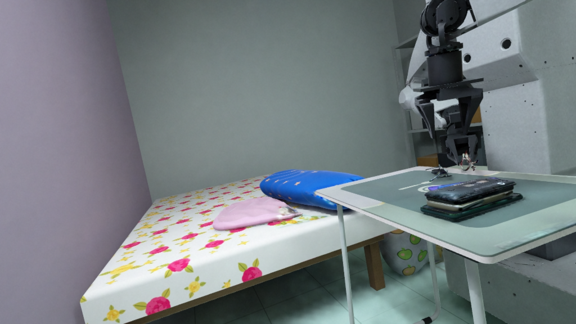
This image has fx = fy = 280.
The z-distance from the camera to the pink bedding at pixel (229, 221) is 1.18m.
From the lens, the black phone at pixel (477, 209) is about 0.46m away.
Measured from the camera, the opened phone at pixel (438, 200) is 0.49m away.
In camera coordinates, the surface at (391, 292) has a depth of 1.22m.
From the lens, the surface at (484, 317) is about 0.42m away.
